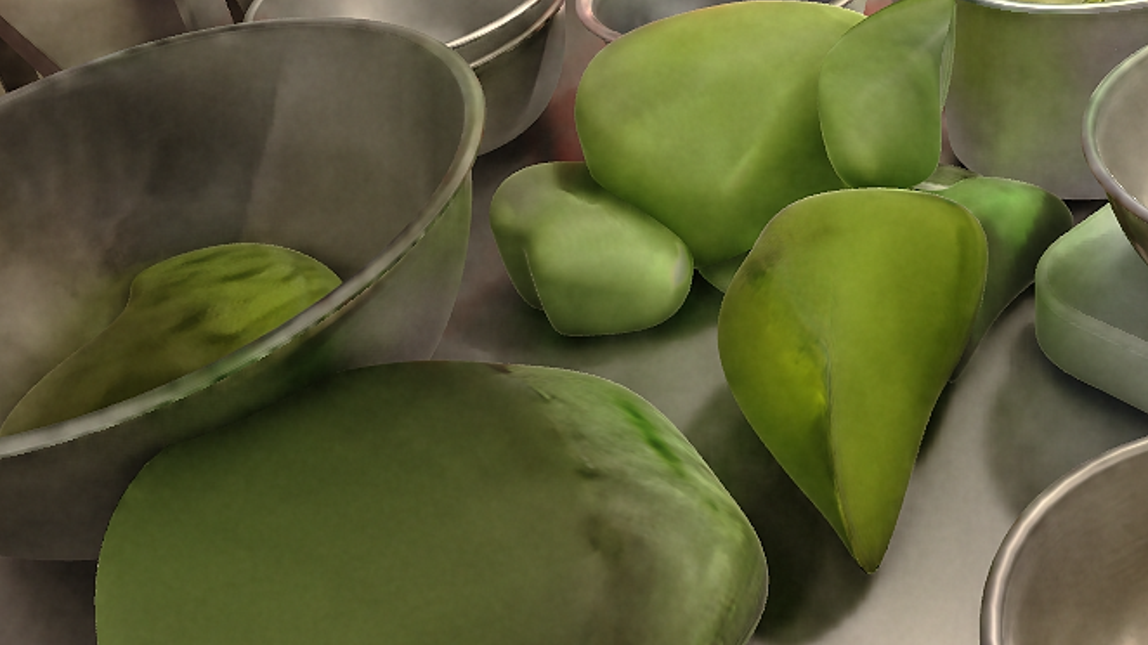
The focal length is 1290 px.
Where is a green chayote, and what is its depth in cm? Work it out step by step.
Pixel: (840, 333)
Edge pixels: (719, 312), (937, 397)
Span in pixels = √((937 - 719)² + (397 - 312)²) = 234 px
Actual span ≈ 7.9 cm
Distance from the camera = focal length × actual span / span in pixels = 1290 × 7.9 / 234 = 43.6 cm
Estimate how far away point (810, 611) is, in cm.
40.7
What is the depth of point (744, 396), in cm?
43.9
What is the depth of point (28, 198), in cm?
62.6
